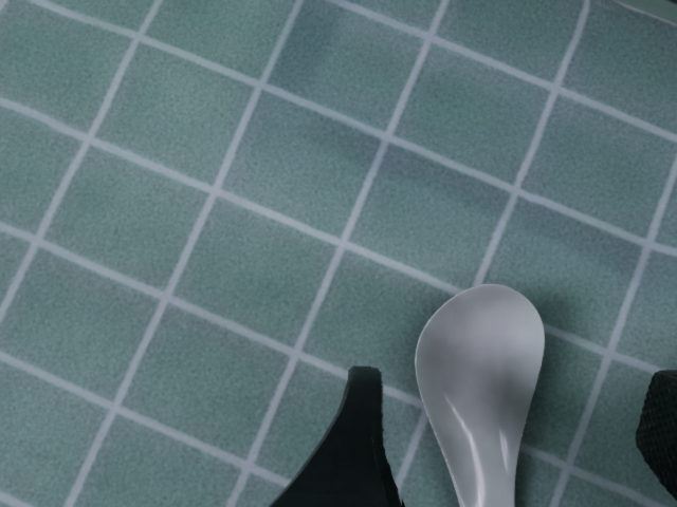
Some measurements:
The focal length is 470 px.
Input: Please estimate how far the white spoon near (485,378) lies from point (533,311). [centimeters]
Output: 3.2
Input: How far from the camera would you say the white spoon near (485,378) is (centimeters)?
Output: 15.2
Input: From point (408,465), how far is point (653,248) (centimeters)?
Output: 10.8
Input: Let me know the depth of point (408,465). [centimeters]
Output: 15.2
Input: Has point (533,311) got more than 29 cm of space between it and the camera? Yes or no?
Output: No.
Input: Quick one: depth of point (664,160) (centimeters)?
Output: 16.2
Input: depth of point (478,502)
[centimeters]
Output: 14.6
Input: How far is point (415,329) from me, looking through this camera (centimeters)?
Output: 15.7
